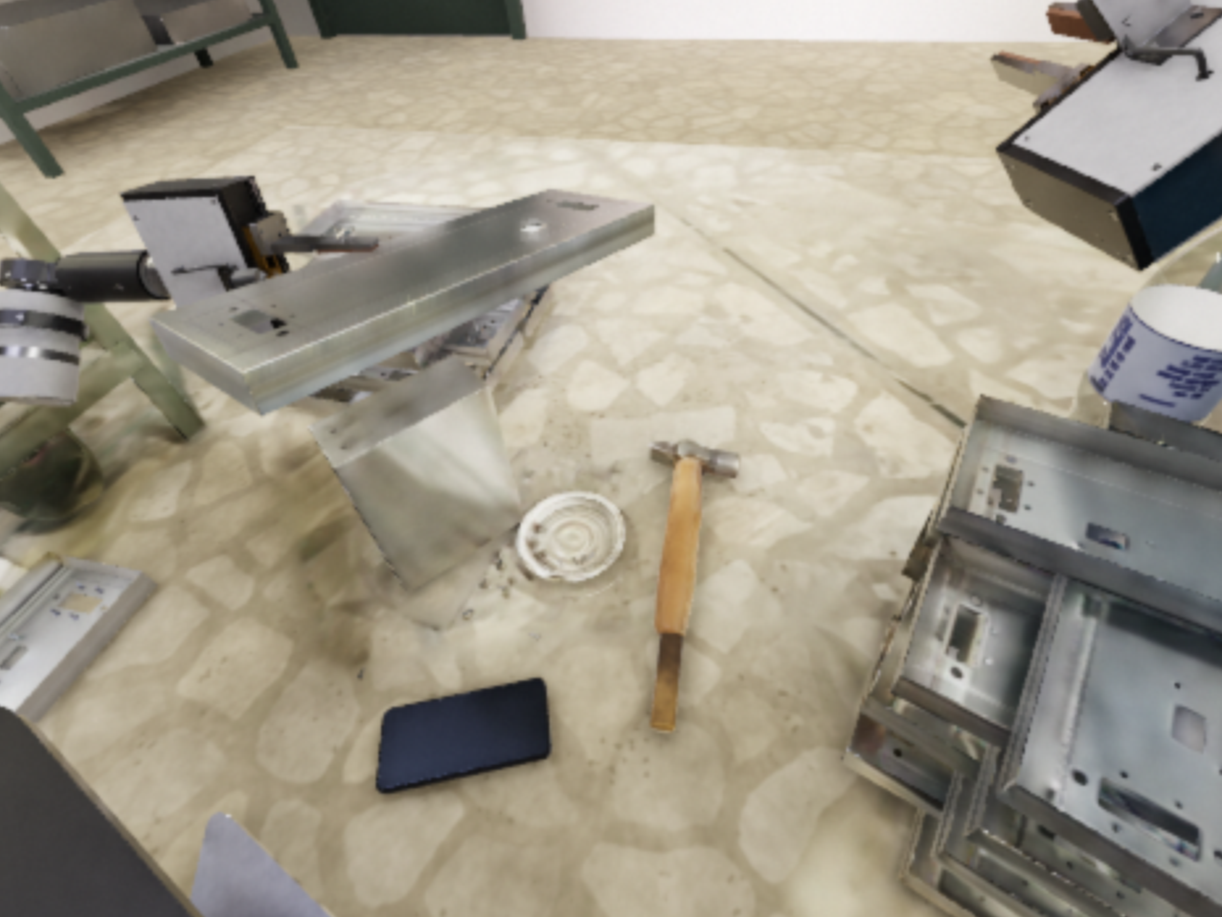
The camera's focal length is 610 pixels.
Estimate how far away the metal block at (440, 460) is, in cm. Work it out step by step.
Actual size ≈ 15.3 cm
Opposite edges: (357, 509), (498, 427)
Size in pixels = √((498 - 357)² + (509 - 427)²) = 163 px
Distance = focal length × actual size / size in pixels = 610 × 15.3 / 163 = 57.3 cm
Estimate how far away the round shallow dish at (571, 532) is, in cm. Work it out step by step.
Actual size ≈ 12.5 cm
Opposite edges: (517, 537), (625, 537)
Size in pixels = 625 - 517 = 108 px
Distance = focal length × actual size / size in pixels = 610 × 12.5 / 108 = 70.6 cm
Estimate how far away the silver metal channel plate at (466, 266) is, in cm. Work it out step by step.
Actual size ≈ 37.5 cm
Opposite edges: (191, 370), (654, 222)
Size in pixels = √((654 - 191)² + (370 - 222)²) = 486 px
Distance = focal length × actual size / size in pixels = 610 × 37.5 / 486 = 47.1 cm
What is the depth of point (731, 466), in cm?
74.1
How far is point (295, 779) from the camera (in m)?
0.543
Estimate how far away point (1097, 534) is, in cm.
47.7
